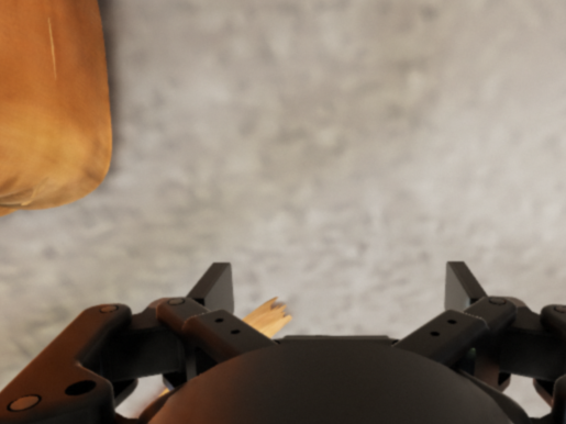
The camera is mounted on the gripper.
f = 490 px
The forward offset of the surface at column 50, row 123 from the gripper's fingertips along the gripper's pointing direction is 60 millimeters.
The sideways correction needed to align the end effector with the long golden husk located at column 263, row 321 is 56 millimeters to the left.
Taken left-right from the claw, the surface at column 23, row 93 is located 157 millimeters to the left.
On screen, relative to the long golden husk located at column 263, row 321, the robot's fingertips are higher.
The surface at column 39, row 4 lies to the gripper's left.
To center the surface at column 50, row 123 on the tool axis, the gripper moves 150 millimeters to the left and 62 millimeters up.
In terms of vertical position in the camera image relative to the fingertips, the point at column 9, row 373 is further down.
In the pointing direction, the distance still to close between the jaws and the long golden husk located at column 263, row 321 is 126 millimeters.
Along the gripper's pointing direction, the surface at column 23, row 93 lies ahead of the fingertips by 52 millimeters.
